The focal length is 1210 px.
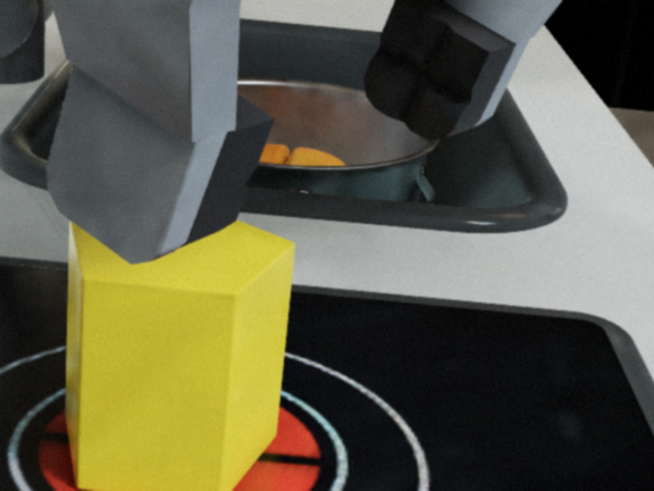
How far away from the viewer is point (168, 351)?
0.194 m

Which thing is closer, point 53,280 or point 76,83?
point 76,83

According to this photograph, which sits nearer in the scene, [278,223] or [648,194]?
[278,223]

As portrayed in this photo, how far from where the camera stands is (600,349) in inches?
10.91

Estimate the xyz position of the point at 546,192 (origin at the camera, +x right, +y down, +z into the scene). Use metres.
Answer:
(0.068, -0.016, 0.375)

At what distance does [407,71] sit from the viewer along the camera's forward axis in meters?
0.189

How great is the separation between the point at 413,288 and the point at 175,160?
189 mm

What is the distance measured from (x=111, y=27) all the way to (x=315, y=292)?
17.9 cm

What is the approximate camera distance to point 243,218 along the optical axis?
342 mm

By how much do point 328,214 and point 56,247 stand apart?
0.262 ft

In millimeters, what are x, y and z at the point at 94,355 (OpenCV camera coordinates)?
(-38, 18, 195)

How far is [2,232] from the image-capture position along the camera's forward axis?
31.5cm

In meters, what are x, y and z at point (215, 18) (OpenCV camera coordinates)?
(-0.010, -0.021, 0.110)

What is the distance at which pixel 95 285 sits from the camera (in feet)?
0.624

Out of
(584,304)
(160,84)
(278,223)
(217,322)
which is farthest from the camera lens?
(278,223)

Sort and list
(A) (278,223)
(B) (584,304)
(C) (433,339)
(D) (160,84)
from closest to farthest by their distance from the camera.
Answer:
(D) (160,84) < (C) (433,339) < (B) (584,304) < (A) (278,223)

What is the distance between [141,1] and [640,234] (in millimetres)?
277

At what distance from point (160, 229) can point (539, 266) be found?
0.711 ft

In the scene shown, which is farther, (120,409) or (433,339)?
(433,339)

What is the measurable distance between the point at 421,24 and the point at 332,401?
8.8 centimetres

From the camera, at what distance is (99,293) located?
0.625 ft

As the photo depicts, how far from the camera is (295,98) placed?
52.6cm

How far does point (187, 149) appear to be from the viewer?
0.123 meters
